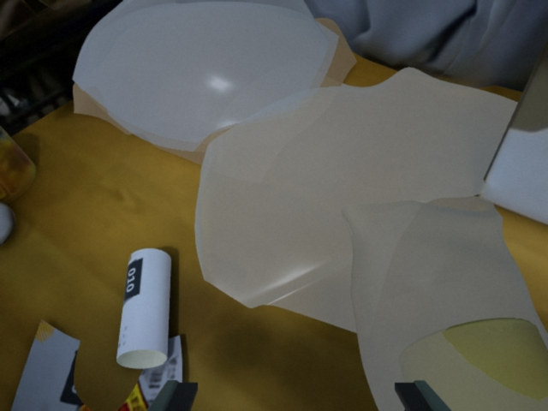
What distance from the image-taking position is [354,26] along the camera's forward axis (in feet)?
1.489

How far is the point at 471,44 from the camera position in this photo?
14.21 inches

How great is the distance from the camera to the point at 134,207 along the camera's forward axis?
0.383m

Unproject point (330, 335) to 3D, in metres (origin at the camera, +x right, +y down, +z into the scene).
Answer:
(0.040, 0.091, 0.285)

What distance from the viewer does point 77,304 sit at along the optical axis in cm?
32.4

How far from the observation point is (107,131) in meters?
0.462

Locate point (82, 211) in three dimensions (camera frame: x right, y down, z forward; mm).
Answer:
(-183, 5, 388)

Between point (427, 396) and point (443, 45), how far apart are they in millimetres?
353

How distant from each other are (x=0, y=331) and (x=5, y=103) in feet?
1.105

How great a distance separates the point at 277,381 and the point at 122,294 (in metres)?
0.144

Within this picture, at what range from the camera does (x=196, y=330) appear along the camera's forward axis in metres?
0.299

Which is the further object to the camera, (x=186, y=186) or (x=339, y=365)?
(x=186, y=186)

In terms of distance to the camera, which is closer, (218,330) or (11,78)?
(218,330)

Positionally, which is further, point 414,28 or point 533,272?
point 414,28

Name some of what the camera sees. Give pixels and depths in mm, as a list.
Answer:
- curled white label (141, 318): 272 mm

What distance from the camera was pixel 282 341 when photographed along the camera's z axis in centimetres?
28.7

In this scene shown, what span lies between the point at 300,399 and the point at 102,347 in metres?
0.150

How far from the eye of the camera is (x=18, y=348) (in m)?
0.306
